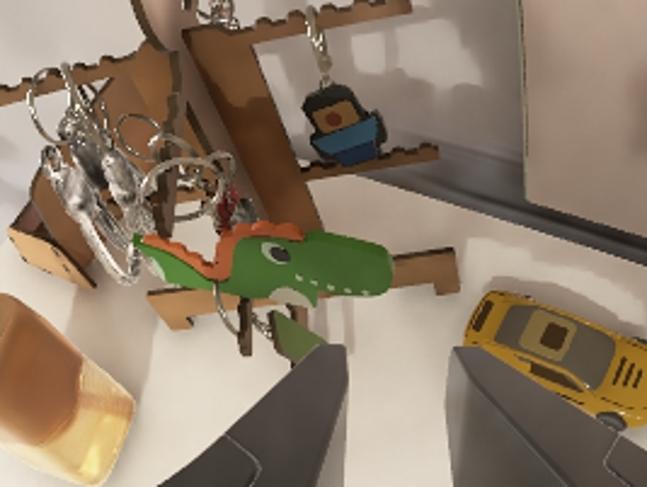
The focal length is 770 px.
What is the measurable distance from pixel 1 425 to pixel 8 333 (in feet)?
0.118

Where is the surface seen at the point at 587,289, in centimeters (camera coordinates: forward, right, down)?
(31.3, 11.3, 1.9)

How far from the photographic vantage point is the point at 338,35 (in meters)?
0.333

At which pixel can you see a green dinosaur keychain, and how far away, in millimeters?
(270, 258), 209 millimeters

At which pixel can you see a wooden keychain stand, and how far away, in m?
(192, 90), 0.213 m

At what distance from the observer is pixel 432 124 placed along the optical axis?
0.352 metres

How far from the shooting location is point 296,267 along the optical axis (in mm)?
213

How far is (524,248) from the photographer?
1.090ft

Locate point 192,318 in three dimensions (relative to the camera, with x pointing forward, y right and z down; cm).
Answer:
(35.1, -6.1, 3.5)

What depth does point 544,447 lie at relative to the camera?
0.071m

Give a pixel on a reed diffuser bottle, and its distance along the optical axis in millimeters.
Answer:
[64, 393], 277 millimeters

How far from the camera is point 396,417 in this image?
0.301 meters

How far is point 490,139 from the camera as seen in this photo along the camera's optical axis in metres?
0.338

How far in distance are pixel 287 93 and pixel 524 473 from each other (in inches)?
13.22

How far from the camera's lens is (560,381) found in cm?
27.5

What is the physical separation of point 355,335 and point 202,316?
0.242ft

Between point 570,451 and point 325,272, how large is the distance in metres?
0.146

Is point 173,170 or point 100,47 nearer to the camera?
point 173,170
